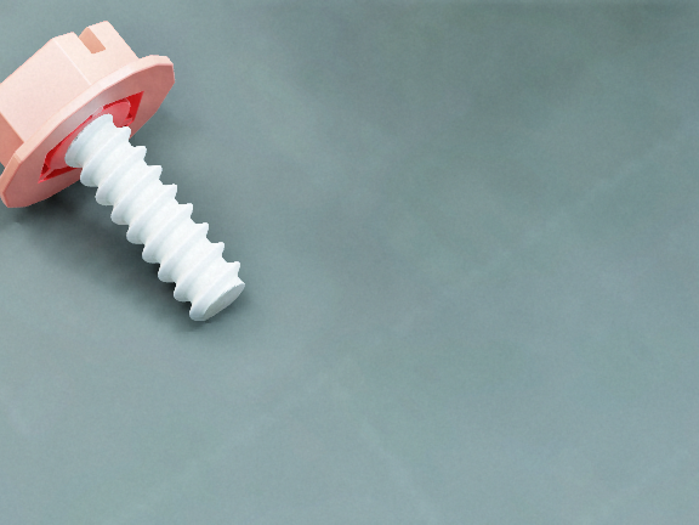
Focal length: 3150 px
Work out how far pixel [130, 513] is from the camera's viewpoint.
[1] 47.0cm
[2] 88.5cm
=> [1]
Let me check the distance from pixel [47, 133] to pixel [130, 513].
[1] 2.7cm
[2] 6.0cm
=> [2]
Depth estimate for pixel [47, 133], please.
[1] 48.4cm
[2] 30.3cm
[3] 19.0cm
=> [1]
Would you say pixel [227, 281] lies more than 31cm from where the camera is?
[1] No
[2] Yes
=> [2]
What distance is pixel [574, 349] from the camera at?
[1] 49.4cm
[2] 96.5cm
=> [1]
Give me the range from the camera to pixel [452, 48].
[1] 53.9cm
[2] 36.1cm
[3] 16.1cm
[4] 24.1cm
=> [1]
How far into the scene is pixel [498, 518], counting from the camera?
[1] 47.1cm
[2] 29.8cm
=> [1]
